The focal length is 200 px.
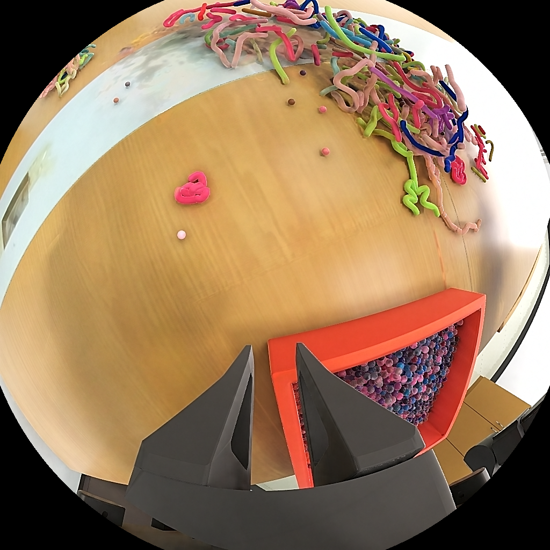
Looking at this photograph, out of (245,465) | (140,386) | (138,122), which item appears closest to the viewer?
(245,465)

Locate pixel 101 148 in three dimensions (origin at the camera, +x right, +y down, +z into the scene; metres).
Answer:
(-0.195, -0.142, 0.138)

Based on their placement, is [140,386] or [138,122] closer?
[138,122]

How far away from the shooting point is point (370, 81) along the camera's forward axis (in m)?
0.118

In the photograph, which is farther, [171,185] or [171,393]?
[171,393]

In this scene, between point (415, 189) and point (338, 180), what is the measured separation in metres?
0.089

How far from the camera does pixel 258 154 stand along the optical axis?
15.7cm

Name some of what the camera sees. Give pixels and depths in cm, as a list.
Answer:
- long pale pink strand [435, 172]: 16.7 cm
- pink looped strand [458, 163]: 16.3 cm
- pink coiled strand [195, 188]: 14.9 cm

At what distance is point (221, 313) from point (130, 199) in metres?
0.140

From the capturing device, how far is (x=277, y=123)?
15.4 cm

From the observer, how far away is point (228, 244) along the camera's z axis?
164mm

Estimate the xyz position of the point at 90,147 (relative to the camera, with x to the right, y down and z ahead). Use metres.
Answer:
(-0.218, -0.151, 0.136)

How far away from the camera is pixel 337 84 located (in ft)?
0.429

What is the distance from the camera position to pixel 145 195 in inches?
6.00

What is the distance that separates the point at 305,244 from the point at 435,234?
159 mm

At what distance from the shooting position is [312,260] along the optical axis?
0.171m

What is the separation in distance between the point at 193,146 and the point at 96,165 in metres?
0.124

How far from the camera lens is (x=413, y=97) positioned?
4.29 inches
